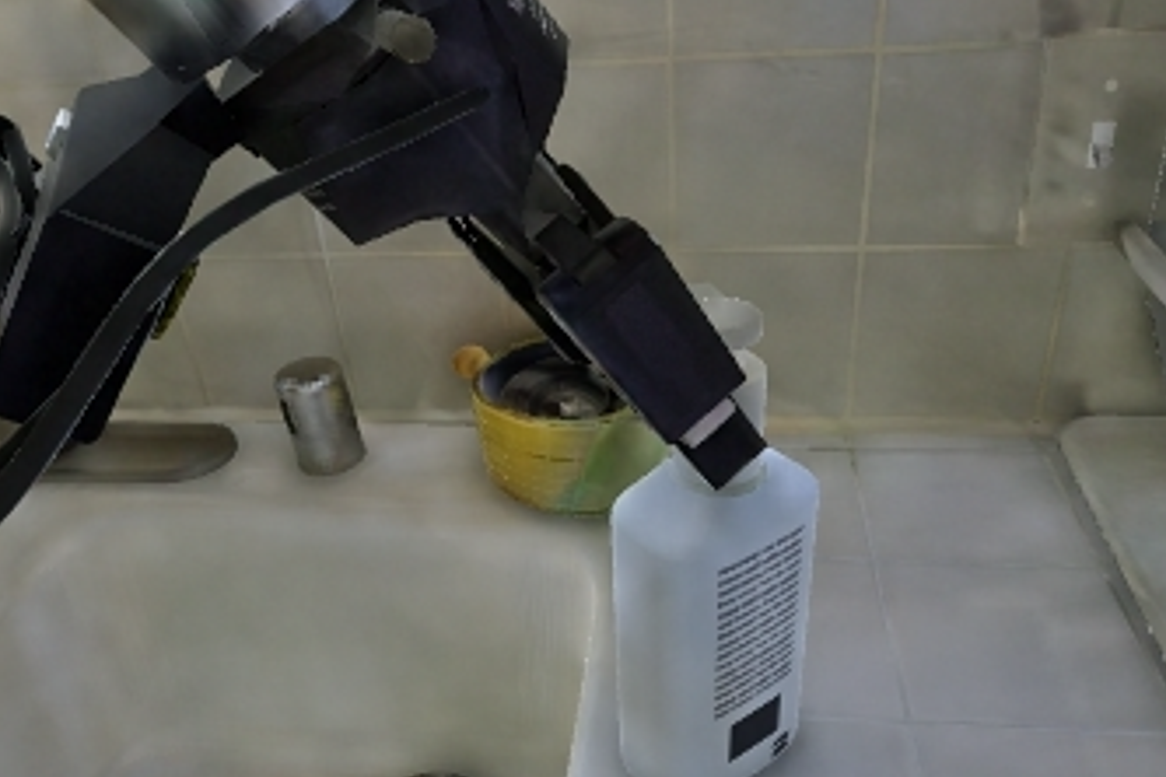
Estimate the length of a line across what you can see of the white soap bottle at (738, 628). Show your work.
True size ~ 7.4 cm
Opposite edges: (617, 628), (805, 628)
Size in the image = 805 - 617 = 188 px
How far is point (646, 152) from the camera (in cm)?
56.7
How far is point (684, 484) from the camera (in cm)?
34.2
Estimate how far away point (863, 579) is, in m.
0.512
